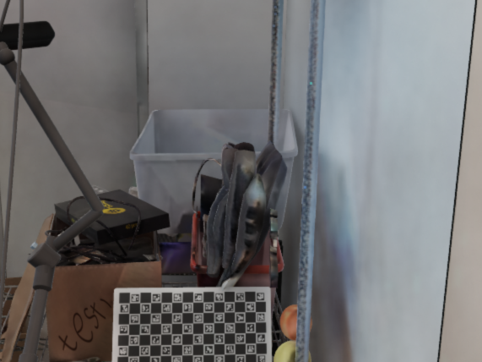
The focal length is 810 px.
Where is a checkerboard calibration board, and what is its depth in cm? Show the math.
Pixel: (236, 326)
Opposite edges: (112, 341), (271, 340)
Size in pixels = √((271 − 112)² + (341 − 340)²) = 159 px
True size ≈ 30.0 cm
Depth = focal length × true size / size in pixels = 810 × 30.0 / 159 = 152.8 cm
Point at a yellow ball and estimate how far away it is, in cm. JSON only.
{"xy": [289, 350], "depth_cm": 153.4}
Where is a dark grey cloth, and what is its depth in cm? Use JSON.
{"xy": [228, 230], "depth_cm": 153.3}
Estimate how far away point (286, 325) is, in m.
1.58
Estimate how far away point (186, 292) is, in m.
1.56
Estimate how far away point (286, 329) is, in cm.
157.4
